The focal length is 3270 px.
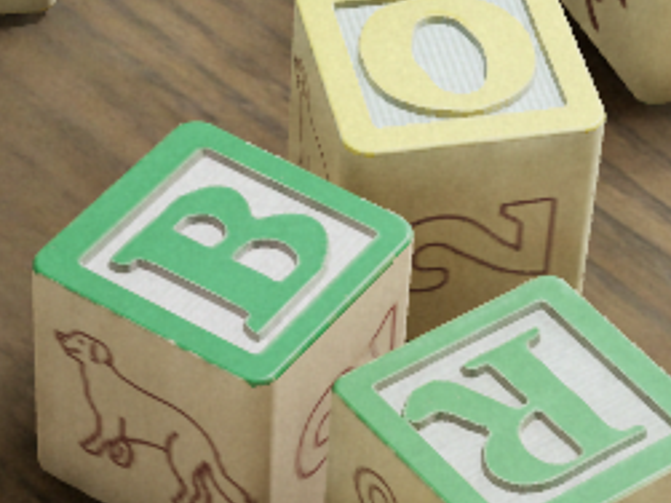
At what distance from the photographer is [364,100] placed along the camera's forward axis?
360 mm

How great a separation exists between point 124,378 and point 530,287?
43 mm

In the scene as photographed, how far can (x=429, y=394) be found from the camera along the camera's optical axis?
32.7 cm

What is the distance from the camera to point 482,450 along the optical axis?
1.058 ft

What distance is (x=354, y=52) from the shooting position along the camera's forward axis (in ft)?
1.204

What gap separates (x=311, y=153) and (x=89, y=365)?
0.045 meters

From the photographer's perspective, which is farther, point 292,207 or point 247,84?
point 247,84

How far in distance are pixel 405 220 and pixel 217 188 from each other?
0.020 meters

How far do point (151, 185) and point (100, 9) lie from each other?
0.242 ft

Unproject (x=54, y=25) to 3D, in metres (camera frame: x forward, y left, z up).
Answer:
(0.414, 0.035, 0.029)

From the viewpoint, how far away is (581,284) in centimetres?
37.7

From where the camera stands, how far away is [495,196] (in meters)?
0.362

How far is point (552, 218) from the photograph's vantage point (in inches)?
14.42

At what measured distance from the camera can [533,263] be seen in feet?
1.216

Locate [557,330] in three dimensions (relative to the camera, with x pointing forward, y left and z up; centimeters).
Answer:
(33.6, -2.3, -0.8)

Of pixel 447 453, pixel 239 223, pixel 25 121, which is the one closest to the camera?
pixel 447 453
